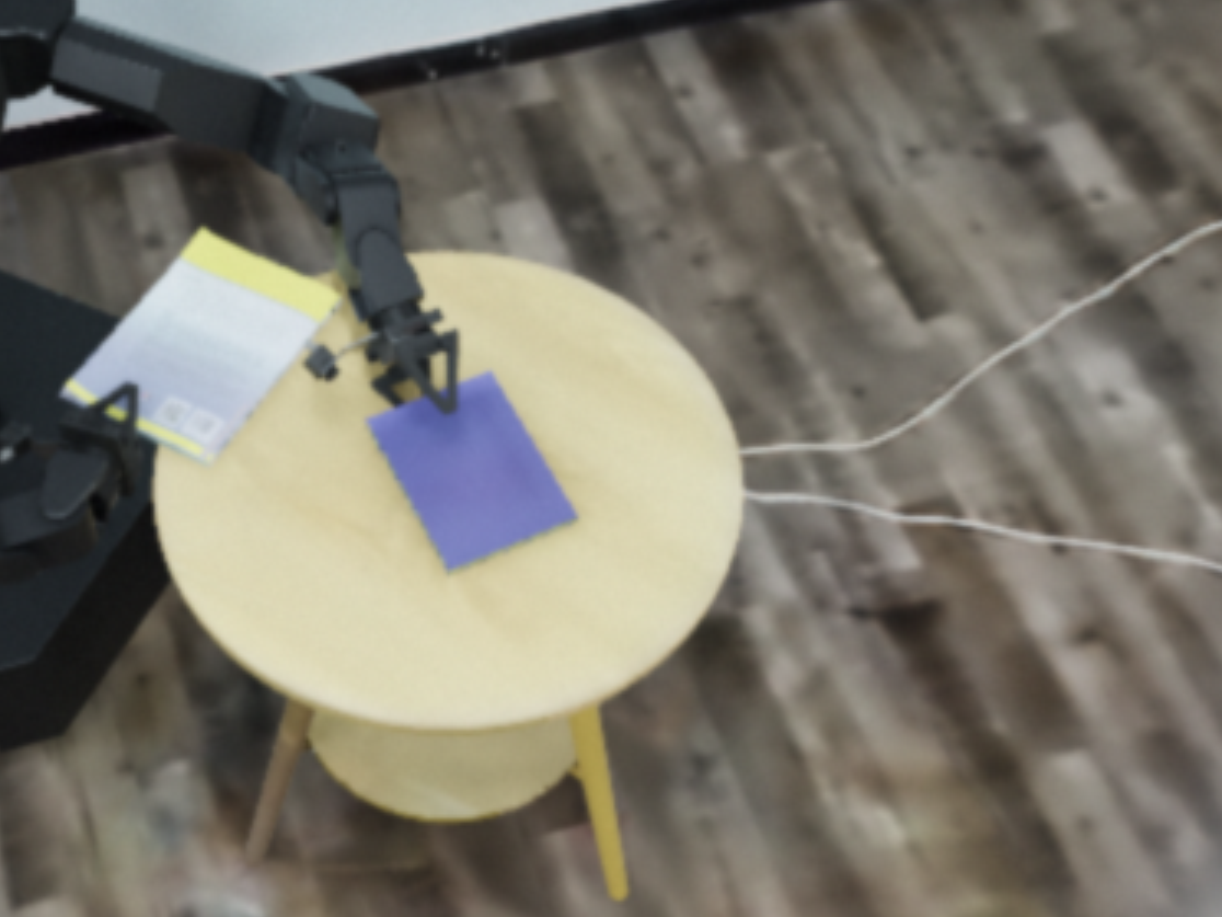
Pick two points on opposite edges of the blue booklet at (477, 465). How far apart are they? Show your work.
Actual span ≈ 15.1 cm
Edge pixels: (407, 505), (530, 437)
Span in the image = √((530 - 407)² + (505 - 437)²) = 141 px
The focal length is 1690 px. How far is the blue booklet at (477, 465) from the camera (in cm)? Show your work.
Depth = focal length · actual span / span in the image = 1690 · 15.1 / 141 = 181.0 cm
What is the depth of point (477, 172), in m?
2.98
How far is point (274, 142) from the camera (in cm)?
189.3
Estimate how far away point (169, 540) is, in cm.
170.0
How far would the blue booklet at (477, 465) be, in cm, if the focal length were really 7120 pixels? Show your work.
Depth = focal length · actual span / span in the image = 7120 · 15.1 / 141 = 762.5 cm
